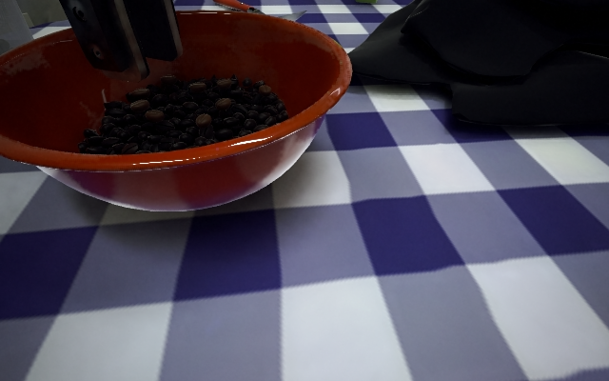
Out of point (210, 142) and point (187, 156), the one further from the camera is point (210, 142).
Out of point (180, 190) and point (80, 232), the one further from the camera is point (80, 232).
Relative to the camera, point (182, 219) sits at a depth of 14.6 cm.
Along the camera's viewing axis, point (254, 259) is 13.1 cm out.
